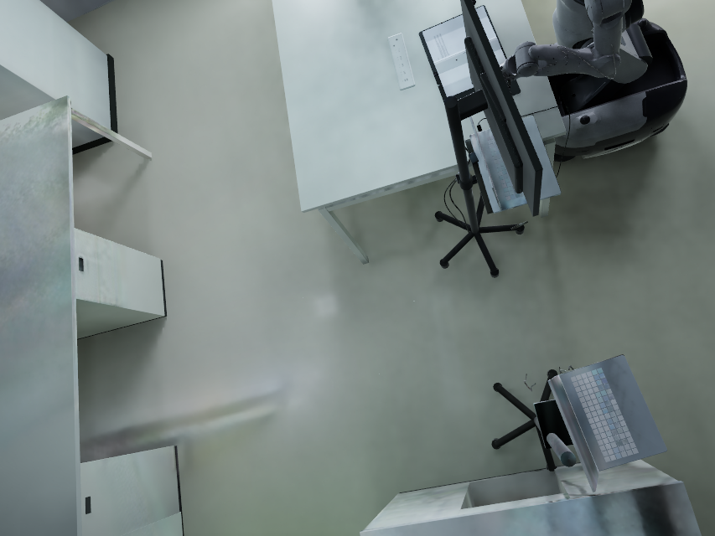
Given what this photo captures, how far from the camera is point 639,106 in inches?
91.11

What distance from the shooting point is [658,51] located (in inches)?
96.79

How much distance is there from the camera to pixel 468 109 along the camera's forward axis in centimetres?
148.7

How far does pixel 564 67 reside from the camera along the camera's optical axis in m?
1.739

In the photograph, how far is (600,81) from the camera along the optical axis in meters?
2.397

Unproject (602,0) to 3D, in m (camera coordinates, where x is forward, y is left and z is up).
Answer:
(1.503, -0.769, 0.842)

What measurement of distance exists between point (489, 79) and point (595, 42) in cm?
57.3

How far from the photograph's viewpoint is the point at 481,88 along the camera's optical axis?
1.494 m

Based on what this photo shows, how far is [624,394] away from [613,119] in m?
1.411

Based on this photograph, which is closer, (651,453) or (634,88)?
(651,453)

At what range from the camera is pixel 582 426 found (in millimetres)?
1630

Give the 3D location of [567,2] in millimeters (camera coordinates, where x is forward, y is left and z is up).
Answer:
(1723, -756, 953)

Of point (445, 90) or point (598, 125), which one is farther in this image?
point (598, 125)

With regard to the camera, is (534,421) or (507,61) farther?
(534,421)

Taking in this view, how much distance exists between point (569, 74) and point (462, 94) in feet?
2.621

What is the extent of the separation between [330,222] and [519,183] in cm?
112.2

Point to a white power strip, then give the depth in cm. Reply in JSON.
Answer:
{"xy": [401, 55], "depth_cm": 231.2}

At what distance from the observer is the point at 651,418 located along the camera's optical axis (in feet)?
5.189
